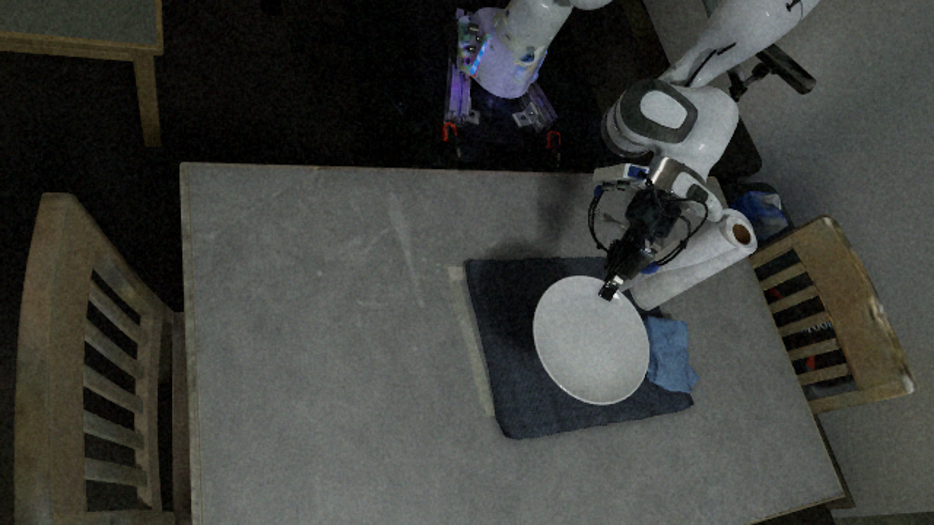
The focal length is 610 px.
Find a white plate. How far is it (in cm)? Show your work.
Location: (574, 343)
Edges: (544, 293), (637, 386)
Apparent span = √((637 - 544)² + (386 - 293)²) = 132 px
True span ≈ 19.5 cm
Distance from the camera = focal length × true span / apparent span = 610 × 19.5 / 132 = 90.1 cm
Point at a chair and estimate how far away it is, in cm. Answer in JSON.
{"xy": [54, 273], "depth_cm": 75.2}
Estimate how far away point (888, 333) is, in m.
1.29
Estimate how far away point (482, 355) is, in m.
1.07
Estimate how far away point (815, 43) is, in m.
2.13
